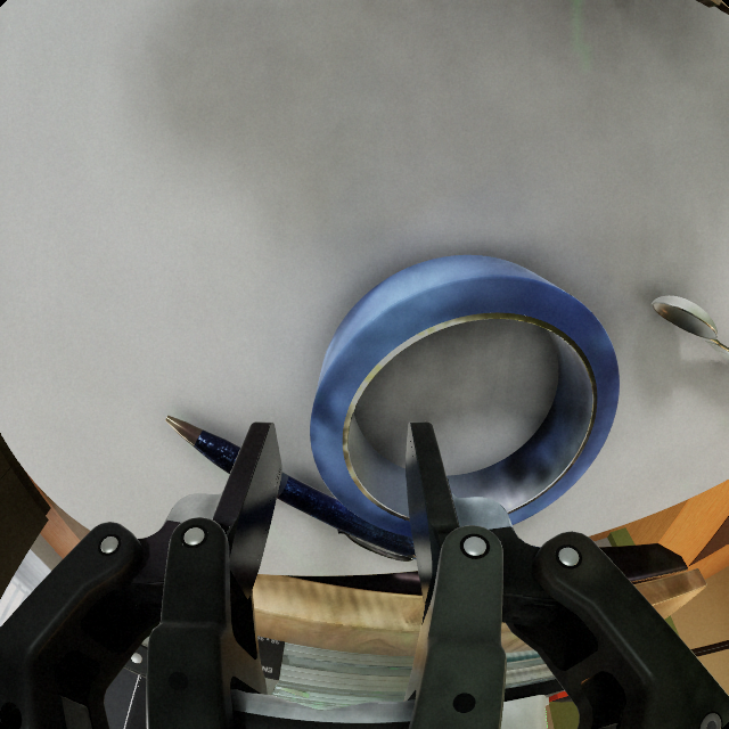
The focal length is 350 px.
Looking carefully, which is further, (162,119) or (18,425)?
(18,425)

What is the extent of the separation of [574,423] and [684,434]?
10.3 cm

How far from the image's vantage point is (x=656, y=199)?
8.0 centimetres

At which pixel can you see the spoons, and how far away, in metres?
(677, 312), 0.094 metres

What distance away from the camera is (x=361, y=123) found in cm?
7.7

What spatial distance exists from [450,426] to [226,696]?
10.6 centimetres

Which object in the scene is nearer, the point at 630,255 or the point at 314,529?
the point at 630,255

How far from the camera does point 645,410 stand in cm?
11.9

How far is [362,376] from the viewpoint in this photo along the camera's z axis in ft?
0.273

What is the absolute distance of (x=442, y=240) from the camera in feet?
0.300

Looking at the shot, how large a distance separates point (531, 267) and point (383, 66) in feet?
0.232

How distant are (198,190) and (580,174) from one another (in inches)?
4.36

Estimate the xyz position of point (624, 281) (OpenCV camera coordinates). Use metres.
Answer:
(0.088, -0.028, 0.094)

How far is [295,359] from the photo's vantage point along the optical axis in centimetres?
10.9

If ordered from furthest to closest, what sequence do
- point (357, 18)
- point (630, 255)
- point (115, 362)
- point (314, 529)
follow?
point (314, 529), point (115, 362), point (630, 255), point (357, 18)

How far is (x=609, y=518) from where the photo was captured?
6.11 inches

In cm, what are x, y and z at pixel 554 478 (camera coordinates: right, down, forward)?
(6.4, 3.8, 10.2)

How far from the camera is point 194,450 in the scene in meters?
0.129
